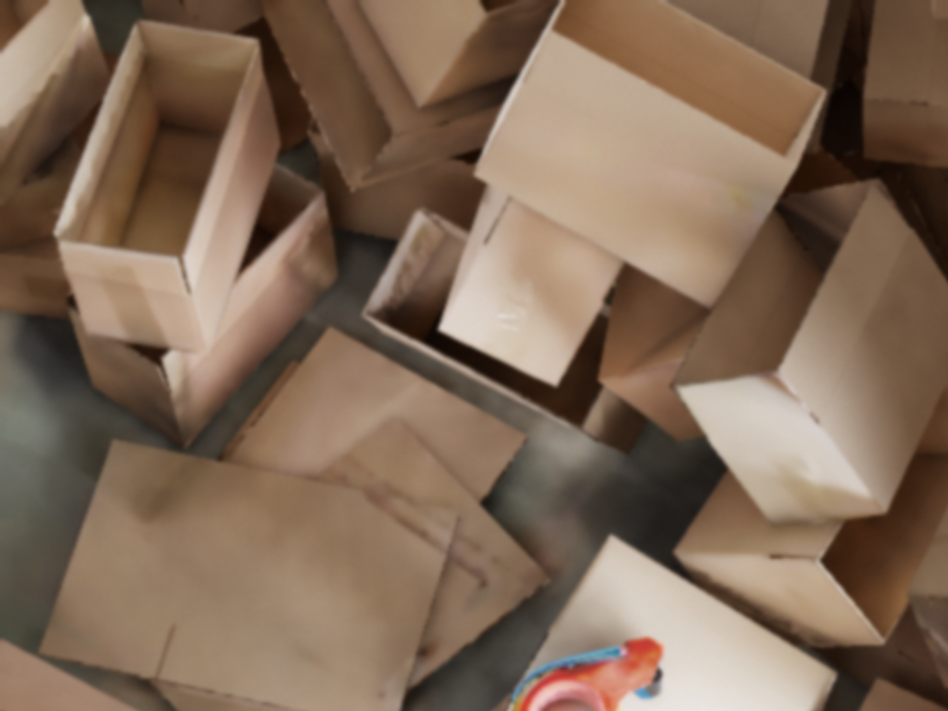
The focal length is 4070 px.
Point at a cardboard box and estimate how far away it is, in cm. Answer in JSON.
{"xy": [590, 99], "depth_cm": 370.7}
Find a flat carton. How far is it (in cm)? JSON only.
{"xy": [332, 411], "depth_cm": 423.9}
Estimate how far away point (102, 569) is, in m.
4.16
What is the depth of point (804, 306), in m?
3.92
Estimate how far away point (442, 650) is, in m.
4.10
